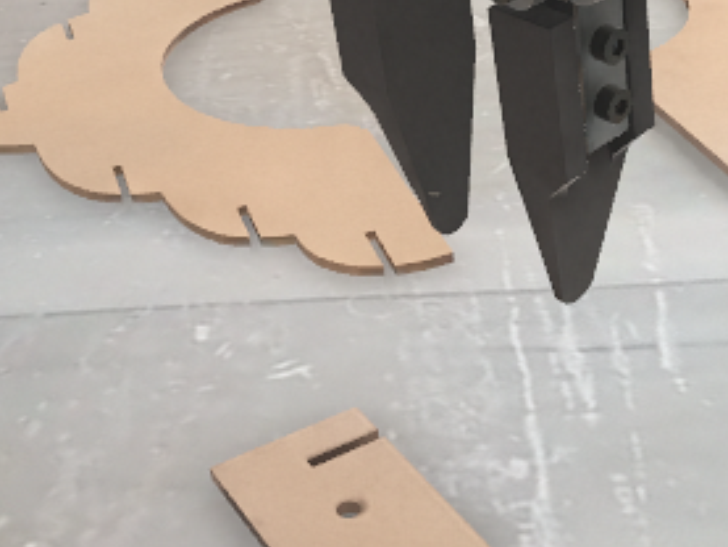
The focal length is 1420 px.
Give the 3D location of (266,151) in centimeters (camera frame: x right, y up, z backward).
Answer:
(-2.7, 3.5, -40.2)

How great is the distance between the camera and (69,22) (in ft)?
1.601

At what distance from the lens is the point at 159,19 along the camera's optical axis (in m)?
0.484

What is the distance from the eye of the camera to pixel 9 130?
0.426 meters

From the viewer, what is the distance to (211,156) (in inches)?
15.82

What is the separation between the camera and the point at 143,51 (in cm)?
46.4

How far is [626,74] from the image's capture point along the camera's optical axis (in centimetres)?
20.9

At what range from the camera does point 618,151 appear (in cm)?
22.0

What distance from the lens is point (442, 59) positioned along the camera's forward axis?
9.46 inches

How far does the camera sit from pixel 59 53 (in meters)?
0.467
